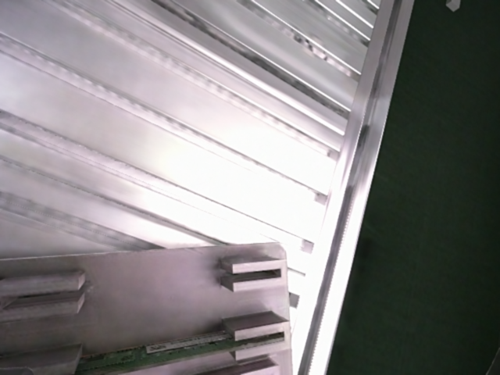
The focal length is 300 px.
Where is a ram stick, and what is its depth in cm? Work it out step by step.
Pixel: (155, 352)
Edges: (75, 369), (277, 333)
Apparent span = √((277 - 75)² + (369 - 333)²) = 205 px
Physical span ≈ 10.3 cm
Depth = focal length × physical span / apparent span = 300 × 10.3 / 205 = 15.1 cm
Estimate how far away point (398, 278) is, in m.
1.344
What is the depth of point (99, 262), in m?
0.164
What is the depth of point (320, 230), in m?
0.231
